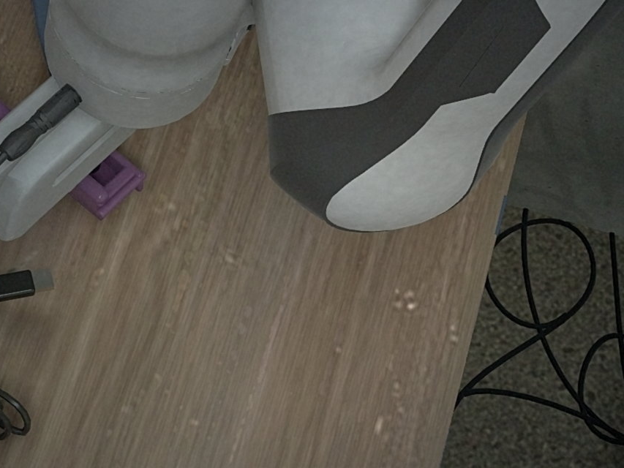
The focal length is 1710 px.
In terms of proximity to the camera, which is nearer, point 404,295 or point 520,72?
point 520,72

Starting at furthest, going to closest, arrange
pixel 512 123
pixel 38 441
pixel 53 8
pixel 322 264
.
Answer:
pixel 322 264
pixel 38 441
pixel 53 8
pixel 512 123

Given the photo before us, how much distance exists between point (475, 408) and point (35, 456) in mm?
1010

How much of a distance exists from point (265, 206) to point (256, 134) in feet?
0.162

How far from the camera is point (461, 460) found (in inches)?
73.96

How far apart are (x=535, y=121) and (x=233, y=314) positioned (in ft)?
2.948

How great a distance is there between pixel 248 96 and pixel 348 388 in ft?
0.657

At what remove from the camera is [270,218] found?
1.032 meters

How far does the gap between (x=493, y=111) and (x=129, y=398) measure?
1.215ft

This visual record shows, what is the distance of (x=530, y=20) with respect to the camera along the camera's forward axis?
0.626 metres

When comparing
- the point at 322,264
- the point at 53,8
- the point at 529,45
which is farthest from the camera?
the point at 322,264

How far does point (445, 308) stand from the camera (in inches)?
40.03

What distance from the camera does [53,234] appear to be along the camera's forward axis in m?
1.015

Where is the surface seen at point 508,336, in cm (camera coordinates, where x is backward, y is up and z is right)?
(-194.7, -11.6, 22.3)

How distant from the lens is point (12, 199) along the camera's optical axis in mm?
825

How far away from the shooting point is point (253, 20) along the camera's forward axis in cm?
79.3

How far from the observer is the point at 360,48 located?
0.709m

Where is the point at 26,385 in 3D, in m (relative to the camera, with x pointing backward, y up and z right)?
(-0.974, -0.086, -0.162)

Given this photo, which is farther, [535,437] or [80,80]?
[535,437]

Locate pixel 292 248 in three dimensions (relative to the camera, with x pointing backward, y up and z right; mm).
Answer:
(-1025, -9, -11)

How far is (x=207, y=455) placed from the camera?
96.5cm

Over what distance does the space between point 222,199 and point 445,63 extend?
403mm
